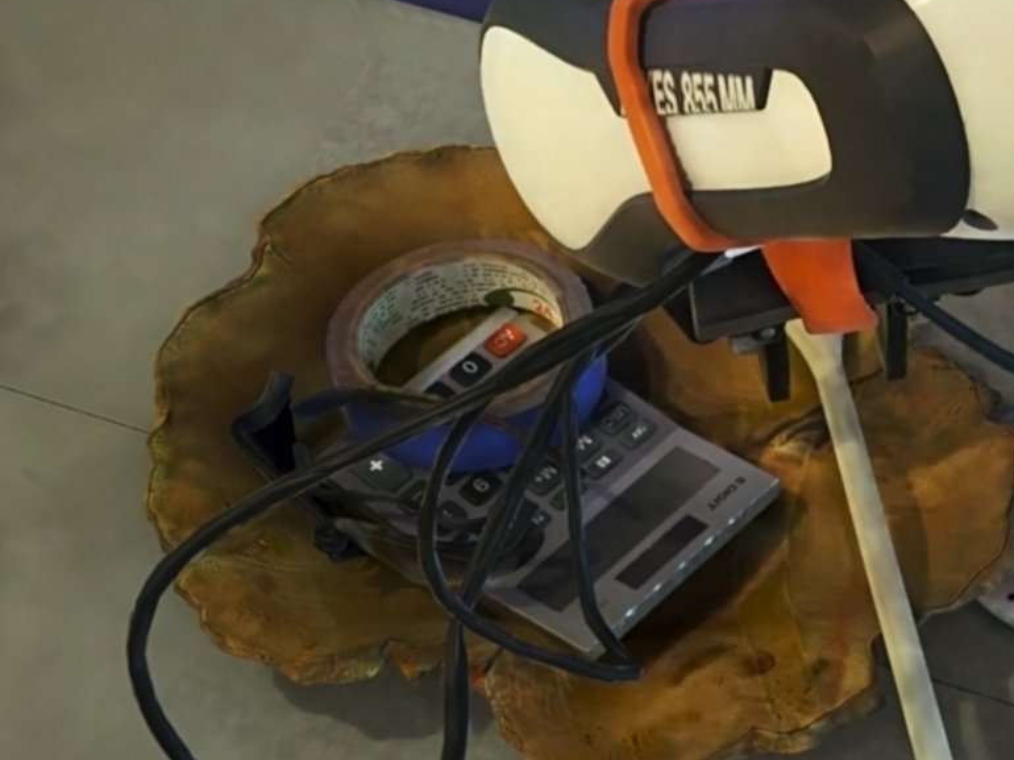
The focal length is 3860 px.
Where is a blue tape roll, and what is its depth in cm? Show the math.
Position in the image: (387, 294)
Edges: (326, 341), (564, 263)
Size in the image = sqrt((564 - 326)^2 + (341 - 263)^2) = 250 px
Actual size: about 9.0 cm
Depth = focal length * actual size / size in the image = 3860 * 9.0 / 250 = 139.0 cm
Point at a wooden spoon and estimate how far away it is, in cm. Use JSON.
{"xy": [853, 481], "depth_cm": 131.9}
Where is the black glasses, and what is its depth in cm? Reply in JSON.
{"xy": [269, 434], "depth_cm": 136.9}
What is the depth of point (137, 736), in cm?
135.1
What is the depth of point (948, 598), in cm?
129.9
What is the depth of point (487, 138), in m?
1.501
